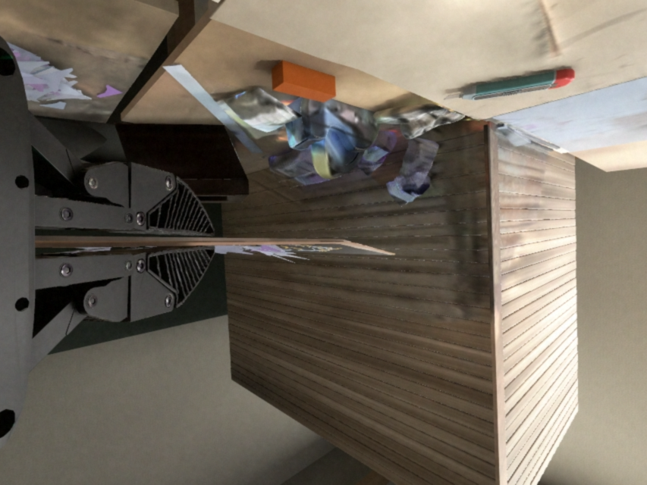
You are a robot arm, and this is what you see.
What's the as-the-crow-flies distance from the black calligraphy panel at <361, 248> to the small orange box at <308, 85>? Answer in a sentence.
The 3D distance between the black calligraphy panel at <361, 248> and the small orange box at <308, 85> comes to 26.3 cm.
Looking at this photo, what's the depth of point <145, 265>? Tell me briefly.
Point <145, 265> appears at a camera distance of 12.7 cm.
Give the depth of the small orange box at <308, 85> relative to the camera. Answer in a sentence.
Seen from the camera, the small orange box at <308, 85> lies at a depth of 47.0 cm.
Which one is closer up, point <11, 370> or the black calligraphy panel at <361, 248>? Answer in a sentence.
Comparing how far point <11, 370> and the black calligraphy panel at <361, 248> are from the camera, the nearer is point <11, 370>.
What's the range from the camera to point <609, 150>? Answer in a sentence.
Seen from the camera, point <609, 150> lies at a depth of 102.3 cm.
How much farther from the camera is point <86, 357> than point <374, 114>? Answer in a sentence.
Seen from the camera, point <86, 357> lies further off than point <374, 114> by about 100.5 cm.
For this image, determine the depth of point <401, 119>. Tell me briefly.
The camera sees point <401, 119> at a depth of 62.8 cm.
If you stretched a string from point <609, 150> straight to point <374, 114>, how long would it be? Tell me briefly.
The straight-line distance between point <609, 150> and point <374, 114> is 85.1 cm.
